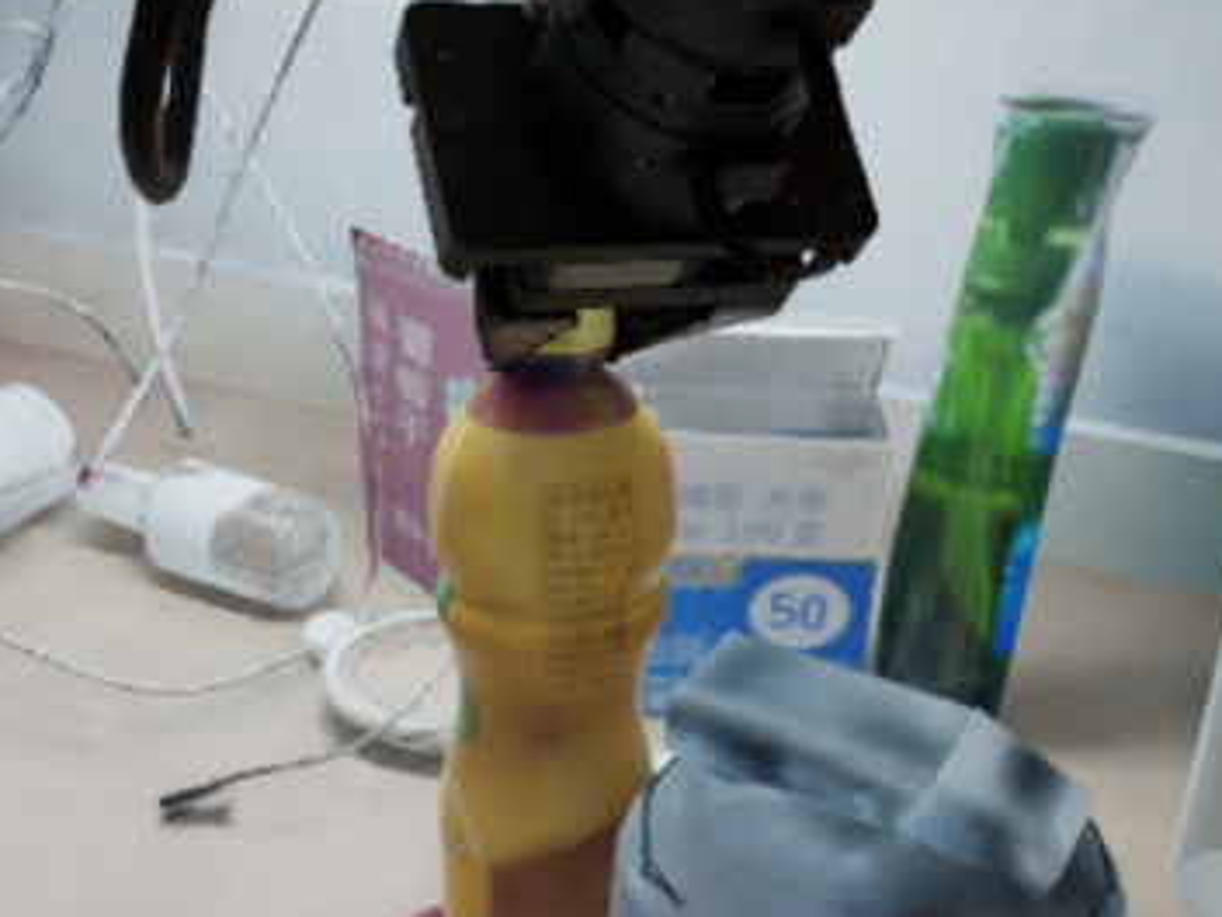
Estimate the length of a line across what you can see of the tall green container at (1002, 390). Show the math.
True size ≈ 5.5 cm
Edge pixels: (933, 372), (1068, 408)
Size in pixels = √((1068 − 933)² + (408 − 372)²) = 140 px
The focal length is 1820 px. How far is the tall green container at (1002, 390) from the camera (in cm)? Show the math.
Distance from the camera = focal length × true size ÷ size in pixels = 1820 × 5.5 ÷ 140 = 71.5 cm
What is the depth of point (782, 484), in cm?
68.3
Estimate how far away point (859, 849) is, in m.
0.315
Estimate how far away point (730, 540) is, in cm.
69.2
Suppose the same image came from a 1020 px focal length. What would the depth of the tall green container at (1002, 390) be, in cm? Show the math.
Distance from the camera = focal length × true size ÷ size in pixels = 1020 × 5.5 ÷ 140 = 40.1 cm
